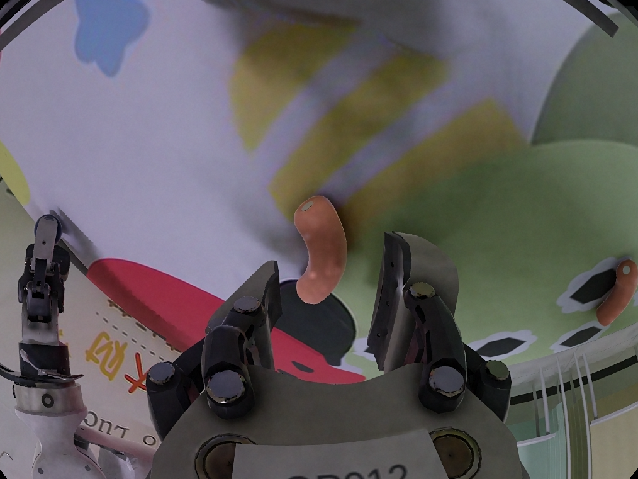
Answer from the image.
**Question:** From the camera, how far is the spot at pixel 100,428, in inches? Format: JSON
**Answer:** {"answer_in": 9.5}

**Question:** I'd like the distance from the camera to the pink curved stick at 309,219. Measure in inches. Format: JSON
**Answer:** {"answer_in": 4.3}

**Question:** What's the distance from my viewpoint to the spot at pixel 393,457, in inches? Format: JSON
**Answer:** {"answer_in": 1.4}

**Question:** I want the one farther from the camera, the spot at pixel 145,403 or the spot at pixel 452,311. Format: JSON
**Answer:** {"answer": "spot at pixel 145,403"}

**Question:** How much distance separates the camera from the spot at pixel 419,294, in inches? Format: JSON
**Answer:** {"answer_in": 2.8}

